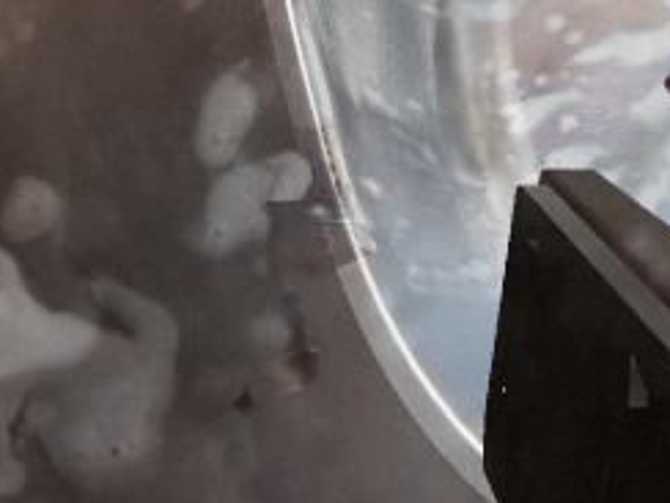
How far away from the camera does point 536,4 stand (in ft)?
1.36

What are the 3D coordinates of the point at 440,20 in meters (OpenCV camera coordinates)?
(0.040, -0.089, 0.413)

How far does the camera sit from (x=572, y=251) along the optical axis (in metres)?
0.07

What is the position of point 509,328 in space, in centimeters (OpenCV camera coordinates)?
(1.2, 0.5, 7.7)

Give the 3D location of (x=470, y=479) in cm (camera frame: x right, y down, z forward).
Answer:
(3.3, 5.6, 26.5)

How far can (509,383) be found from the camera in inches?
3.03

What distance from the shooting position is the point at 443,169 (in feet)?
1.25

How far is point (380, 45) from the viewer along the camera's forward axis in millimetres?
355

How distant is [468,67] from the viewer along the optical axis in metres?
0.41

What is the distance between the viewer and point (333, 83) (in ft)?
1.00

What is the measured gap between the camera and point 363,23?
1.132ft

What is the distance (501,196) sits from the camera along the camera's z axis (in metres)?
0.40
